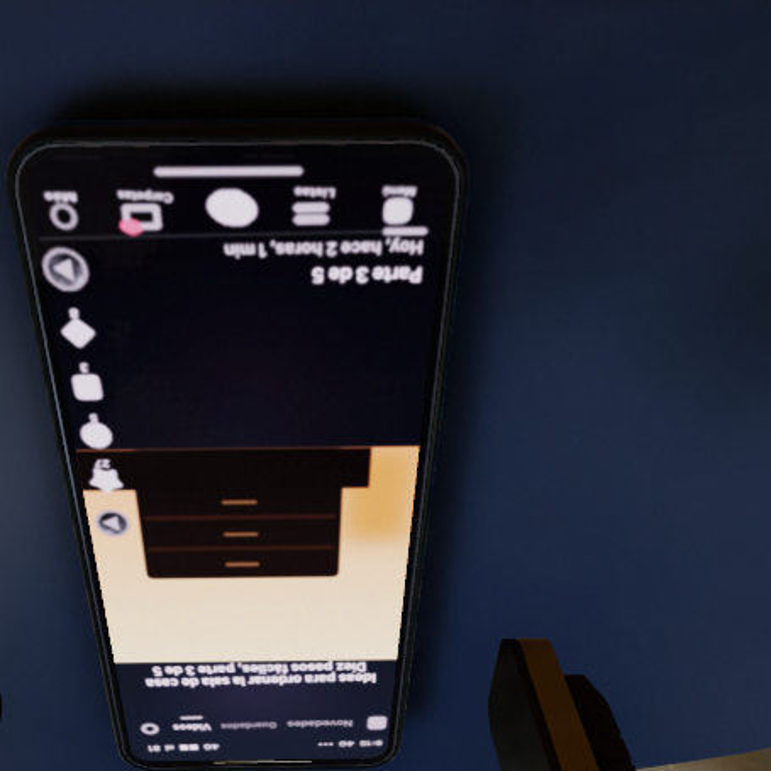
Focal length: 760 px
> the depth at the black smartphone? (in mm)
164
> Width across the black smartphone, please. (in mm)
76
